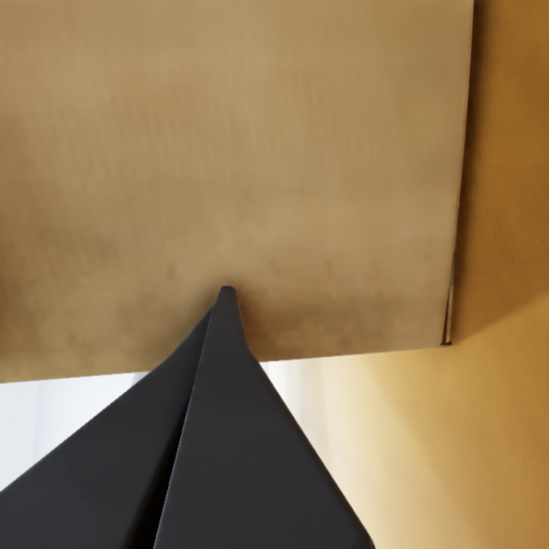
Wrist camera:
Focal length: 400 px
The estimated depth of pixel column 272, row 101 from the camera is 9.5 cm.
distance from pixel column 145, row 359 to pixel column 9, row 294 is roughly 3.8 cm
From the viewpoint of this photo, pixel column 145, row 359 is 11.3 cm away.
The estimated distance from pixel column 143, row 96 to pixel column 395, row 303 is 8.4 cm.
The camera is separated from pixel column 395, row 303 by 11.4 cm.
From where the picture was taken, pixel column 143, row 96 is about 9.2 cm away.
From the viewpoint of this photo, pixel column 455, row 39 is 9.5 cm away.
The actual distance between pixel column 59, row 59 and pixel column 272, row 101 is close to 4.8 cm.
